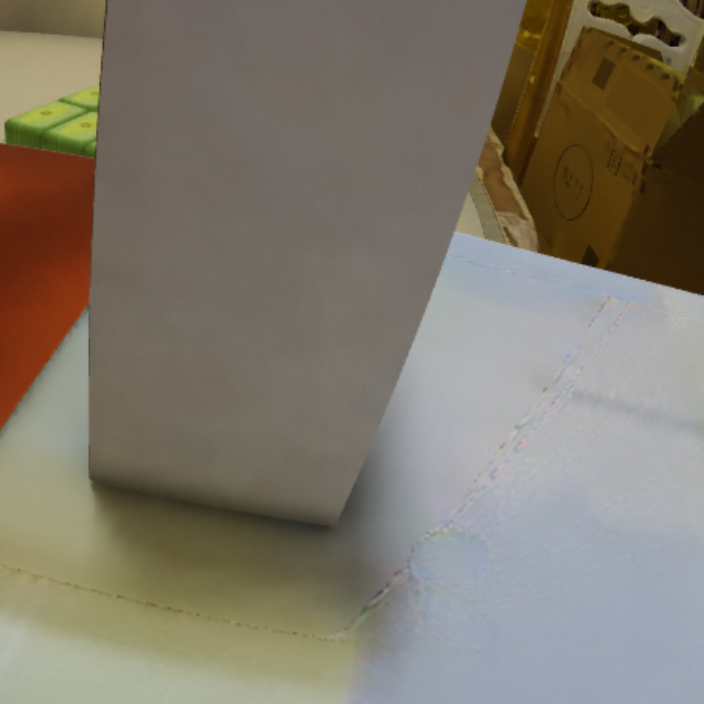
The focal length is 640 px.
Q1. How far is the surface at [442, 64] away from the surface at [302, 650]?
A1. 158 mm.

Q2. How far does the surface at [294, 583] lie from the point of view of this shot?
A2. 194 mm.

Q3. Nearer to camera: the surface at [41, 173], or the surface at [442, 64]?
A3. The surface at [442, 64].

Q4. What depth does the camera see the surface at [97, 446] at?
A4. 188 mm.

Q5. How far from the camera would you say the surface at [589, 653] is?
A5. 197 mm.

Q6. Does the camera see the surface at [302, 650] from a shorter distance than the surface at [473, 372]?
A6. Yes.

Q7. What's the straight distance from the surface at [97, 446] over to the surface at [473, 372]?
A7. 172 mm.

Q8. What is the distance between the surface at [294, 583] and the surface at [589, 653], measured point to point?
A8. 106 mm.

